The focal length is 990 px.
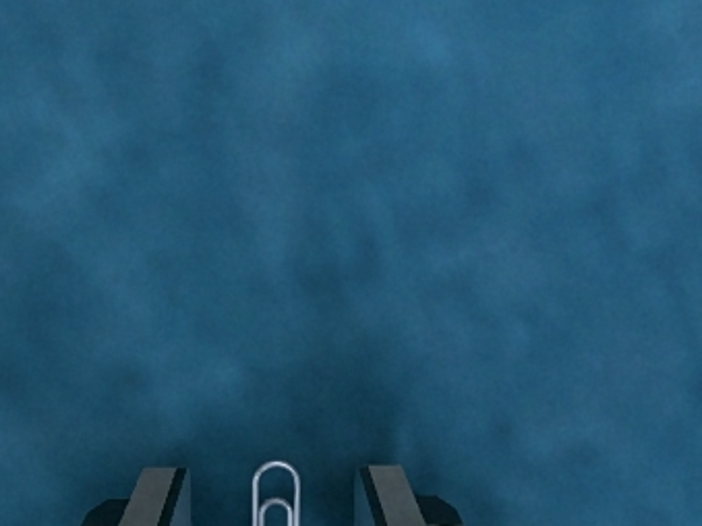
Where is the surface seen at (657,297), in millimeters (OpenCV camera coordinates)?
(48, 5, 158)

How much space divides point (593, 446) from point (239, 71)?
81 millimetres

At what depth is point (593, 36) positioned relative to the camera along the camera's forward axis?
15.1cm

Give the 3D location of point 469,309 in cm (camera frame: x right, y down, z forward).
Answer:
(1.8, 0.7, 15.6)

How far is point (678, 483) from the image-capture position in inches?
6.43

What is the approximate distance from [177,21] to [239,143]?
2.0 centimetres

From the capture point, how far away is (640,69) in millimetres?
152

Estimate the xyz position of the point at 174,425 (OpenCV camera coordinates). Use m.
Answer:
(-0.028, 0.026, 0.155)

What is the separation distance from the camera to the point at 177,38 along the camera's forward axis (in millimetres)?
146

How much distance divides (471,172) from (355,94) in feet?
0.070

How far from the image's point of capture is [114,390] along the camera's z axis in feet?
0.503

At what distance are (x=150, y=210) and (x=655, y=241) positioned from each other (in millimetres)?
78

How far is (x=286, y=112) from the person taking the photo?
0.489 feet

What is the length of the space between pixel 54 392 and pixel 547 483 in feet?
0.262

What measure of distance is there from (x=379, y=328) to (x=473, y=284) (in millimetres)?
16

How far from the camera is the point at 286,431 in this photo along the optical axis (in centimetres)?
15.7

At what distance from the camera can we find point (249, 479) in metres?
0.157

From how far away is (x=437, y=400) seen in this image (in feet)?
0.518
